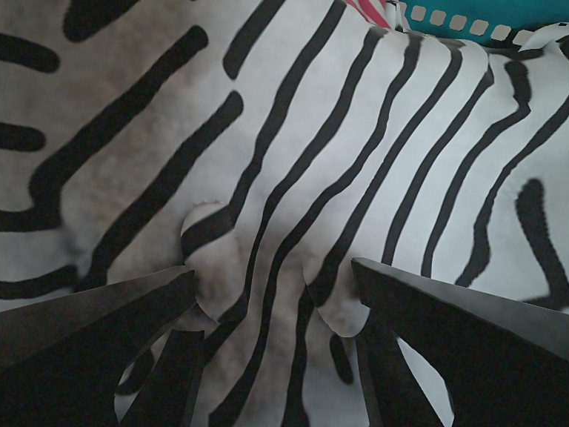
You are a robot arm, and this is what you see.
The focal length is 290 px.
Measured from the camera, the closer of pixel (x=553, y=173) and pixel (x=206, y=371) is pixel (x=206, y=371).
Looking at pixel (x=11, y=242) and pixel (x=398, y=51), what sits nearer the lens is pixel (x=11, y=242).
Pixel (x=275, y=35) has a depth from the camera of 0.092m.
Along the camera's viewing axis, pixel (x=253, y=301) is 0.093m out.
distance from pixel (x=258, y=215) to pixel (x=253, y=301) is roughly 0.028m
